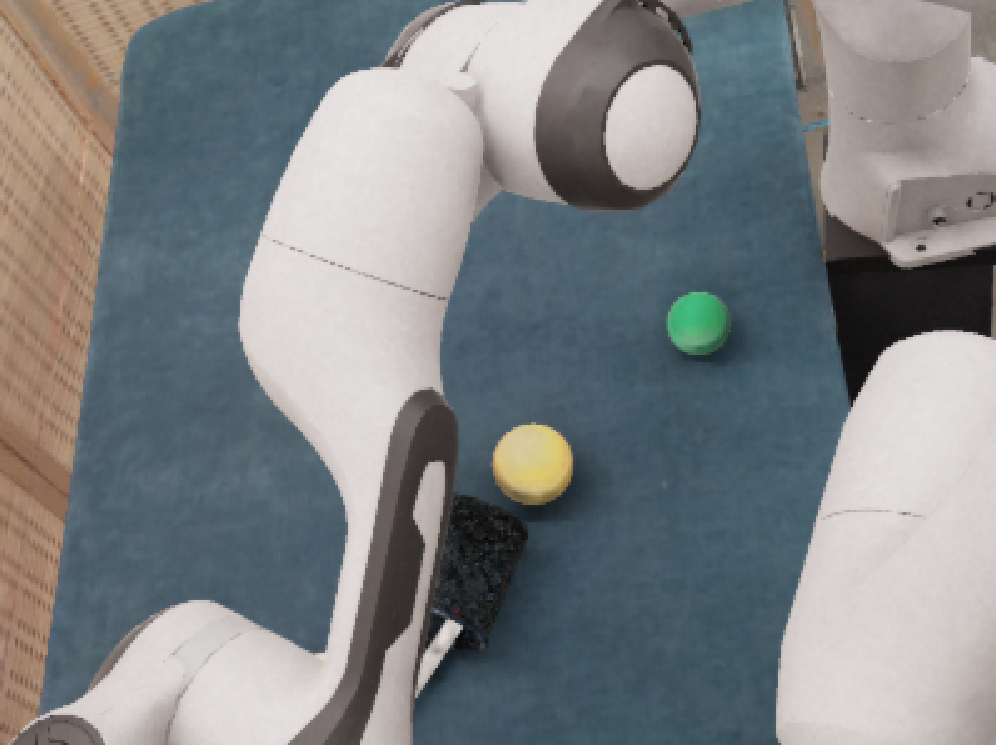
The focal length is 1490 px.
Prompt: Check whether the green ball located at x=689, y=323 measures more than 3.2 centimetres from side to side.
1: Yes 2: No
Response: 1

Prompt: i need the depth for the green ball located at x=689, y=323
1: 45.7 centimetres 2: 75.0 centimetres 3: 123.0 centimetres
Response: 3

